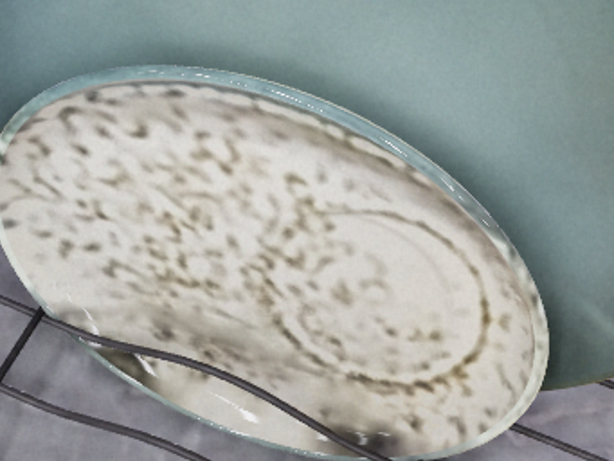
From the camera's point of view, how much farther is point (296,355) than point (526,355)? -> 4.1 cm.
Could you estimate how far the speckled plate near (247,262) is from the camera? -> 25.8 cm.
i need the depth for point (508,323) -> 23.5 cm.
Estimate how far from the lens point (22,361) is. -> 30.1 cm.
